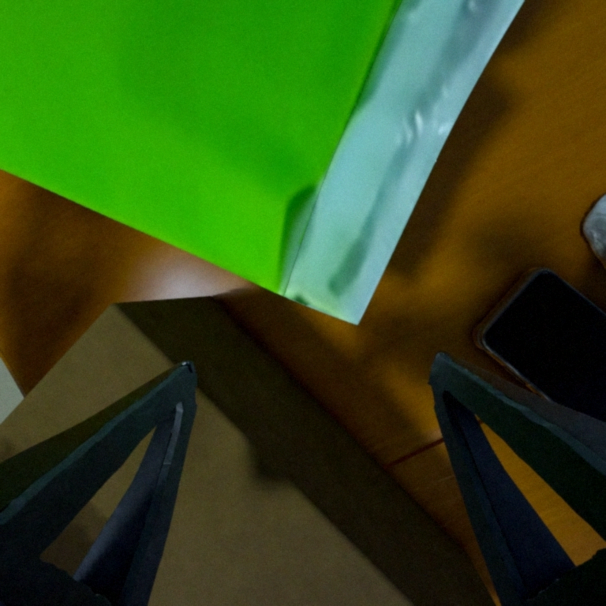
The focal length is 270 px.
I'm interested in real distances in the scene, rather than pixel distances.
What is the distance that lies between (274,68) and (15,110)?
0.109m

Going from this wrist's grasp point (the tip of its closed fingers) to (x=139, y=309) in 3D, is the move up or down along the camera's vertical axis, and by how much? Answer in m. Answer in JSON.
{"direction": "up", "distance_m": 0.021}

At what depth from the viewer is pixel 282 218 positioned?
116 mm

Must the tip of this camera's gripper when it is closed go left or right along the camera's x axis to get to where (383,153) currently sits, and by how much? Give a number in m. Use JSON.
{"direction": "right", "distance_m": 0.032}

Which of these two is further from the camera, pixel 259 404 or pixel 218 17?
pixel 259 404

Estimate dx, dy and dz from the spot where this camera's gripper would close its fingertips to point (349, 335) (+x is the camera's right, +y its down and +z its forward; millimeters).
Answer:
(37, 3, 132)

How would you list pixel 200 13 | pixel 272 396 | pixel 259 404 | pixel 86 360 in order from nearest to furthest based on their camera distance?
1. pixel 200 13
2. pixel 86 360
3. pixel 259 404
4. pixel 272 396

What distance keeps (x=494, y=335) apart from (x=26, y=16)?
1.016 feet

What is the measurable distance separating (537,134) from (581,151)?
37 millimetres

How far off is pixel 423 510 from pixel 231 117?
0.307 m

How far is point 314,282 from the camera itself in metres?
0.118

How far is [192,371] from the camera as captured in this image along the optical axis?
99 millimetres

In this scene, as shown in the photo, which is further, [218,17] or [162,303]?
[162,303]

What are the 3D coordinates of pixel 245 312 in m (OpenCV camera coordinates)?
(-0.050, 0.009, 0.236)

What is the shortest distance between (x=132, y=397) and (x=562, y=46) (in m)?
0.360

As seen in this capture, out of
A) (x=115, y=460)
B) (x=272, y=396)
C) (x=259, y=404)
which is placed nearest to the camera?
(x=115, y=460)

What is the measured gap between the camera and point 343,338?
9.14 inches

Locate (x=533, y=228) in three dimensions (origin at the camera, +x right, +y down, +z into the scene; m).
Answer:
(0.186, -0.060, 0.218)

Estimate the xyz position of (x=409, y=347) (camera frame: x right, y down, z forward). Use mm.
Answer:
(90, 38, 229)

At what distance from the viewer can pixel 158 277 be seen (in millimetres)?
239

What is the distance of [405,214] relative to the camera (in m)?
0.122

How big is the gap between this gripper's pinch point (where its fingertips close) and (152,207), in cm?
9.4

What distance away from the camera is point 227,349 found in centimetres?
17.6

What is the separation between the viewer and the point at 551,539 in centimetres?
6.7

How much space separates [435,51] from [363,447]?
0.856 feet

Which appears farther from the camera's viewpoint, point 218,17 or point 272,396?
point 272,396

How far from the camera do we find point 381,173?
0.389 ft
